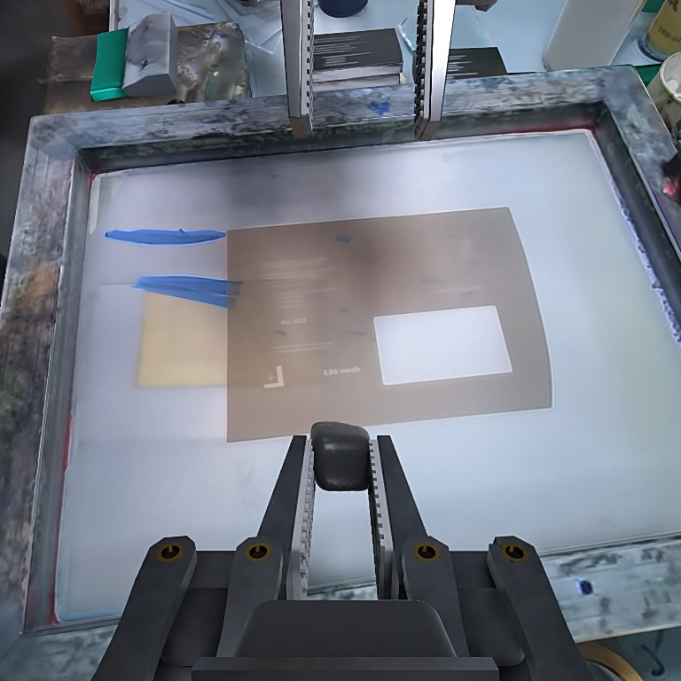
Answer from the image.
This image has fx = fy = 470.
(1) Tell which is farther away: the green grey block @ x=127, y=52 or the black block @ x=332, y=456. Answer in JSON.
Solution: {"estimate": "green grey block"}
(2) How far does the camera sit from the surface at x=414, y=635? (in mm) Answer in JSON.
Solution: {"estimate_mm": 49}
(3) I want to know how far the surface at x=197, y=200 is from the camera. (in mm) Answer in JSON.
Solution: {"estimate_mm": 369}
